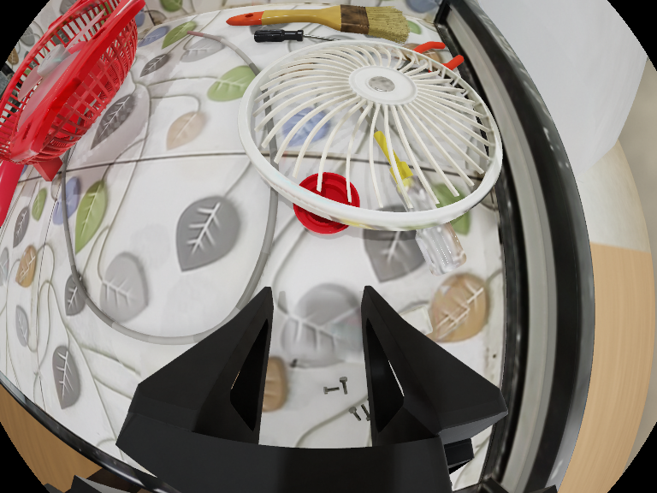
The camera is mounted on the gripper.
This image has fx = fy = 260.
> tool tip to the white fan cage seen at (405,93), distance please
approximately 0.136 metres
> Gripper fingertips — closer to the black screwdriver or the paint brush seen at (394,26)?
the black screwdriver
> You're trying to reach the surface at (284,94). Move left or right?
left
